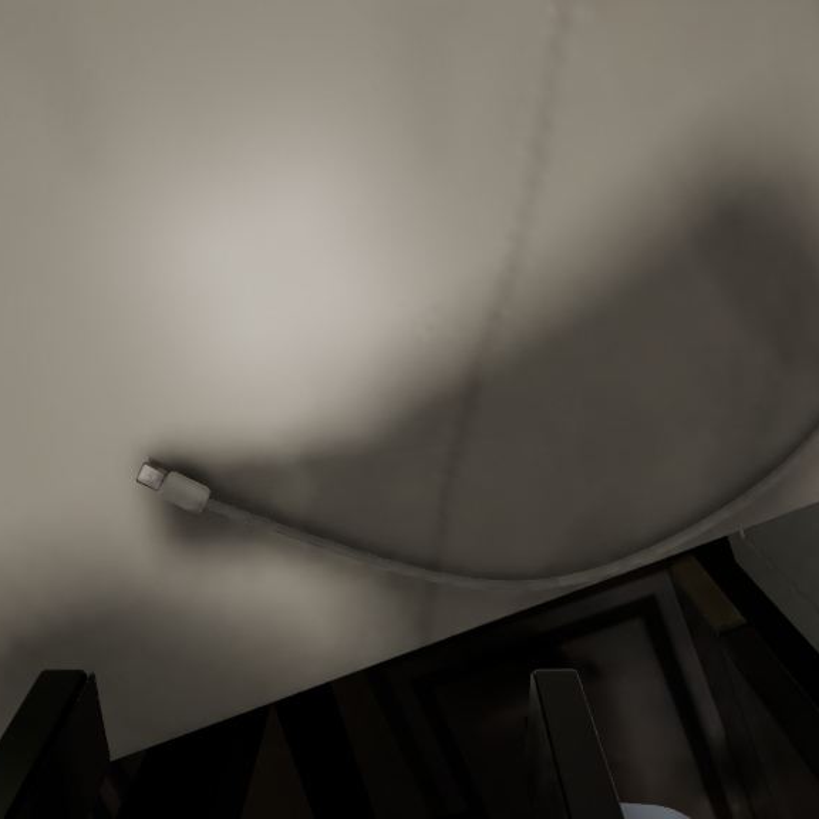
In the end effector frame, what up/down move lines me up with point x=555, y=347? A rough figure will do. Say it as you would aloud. Up by four centimetres.
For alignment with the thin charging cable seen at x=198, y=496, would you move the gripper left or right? Left.
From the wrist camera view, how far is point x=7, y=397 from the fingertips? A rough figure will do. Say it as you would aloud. Thirteen centimetres.
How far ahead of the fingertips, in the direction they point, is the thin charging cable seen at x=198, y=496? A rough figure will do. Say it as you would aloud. Eight centimetres.
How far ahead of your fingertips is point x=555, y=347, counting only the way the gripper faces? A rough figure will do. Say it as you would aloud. Nine centimetres.
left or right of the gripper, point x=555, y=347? Right.
